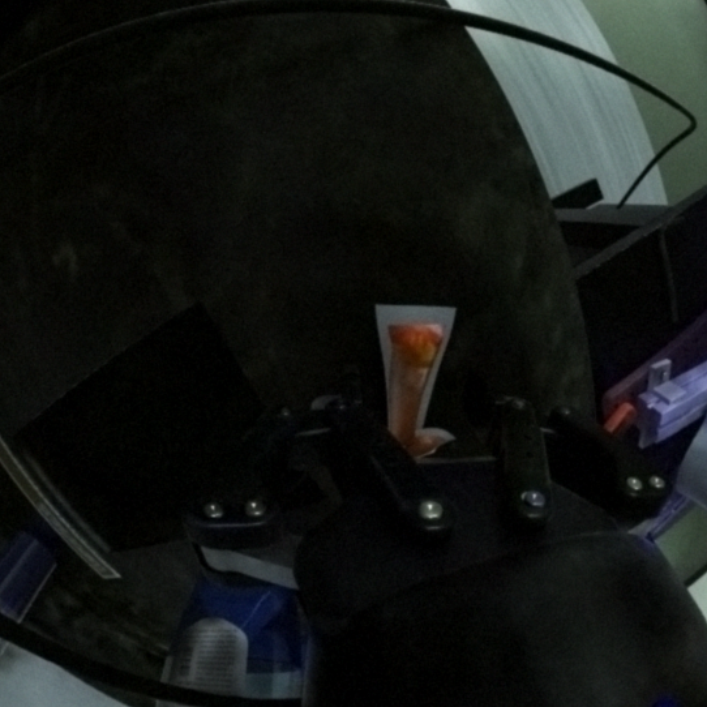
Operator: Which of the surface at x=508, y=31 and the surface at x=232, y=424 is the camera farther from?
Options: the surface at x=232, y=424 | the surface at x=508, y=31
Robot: the surface at x=232, y=424
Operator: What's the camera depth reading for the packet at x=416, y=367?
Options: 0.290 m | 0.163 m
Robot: 0.163 m
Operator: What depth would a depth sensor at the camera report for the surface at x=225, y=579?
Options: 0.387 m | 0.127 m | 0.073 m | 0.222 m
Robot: 0.073 m
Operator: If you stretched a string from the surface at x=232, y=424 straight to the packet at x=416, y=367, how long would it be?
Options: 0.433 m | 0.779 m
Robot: 0.433 m
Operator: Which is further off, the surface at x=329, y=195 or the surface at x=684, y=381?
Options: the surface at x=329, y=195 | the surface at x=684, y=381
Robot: the surface at x=684, y=381
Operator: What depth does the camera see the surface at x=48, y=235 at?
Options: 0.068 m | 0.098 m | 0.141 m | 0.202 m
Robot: 0.141 m
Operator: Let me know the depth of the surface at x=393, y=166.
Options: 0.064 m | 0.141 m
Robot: 0.141 m
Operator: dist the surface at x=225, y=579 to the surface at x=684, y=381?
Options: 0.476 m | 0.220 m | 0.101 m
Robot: 0.476 m
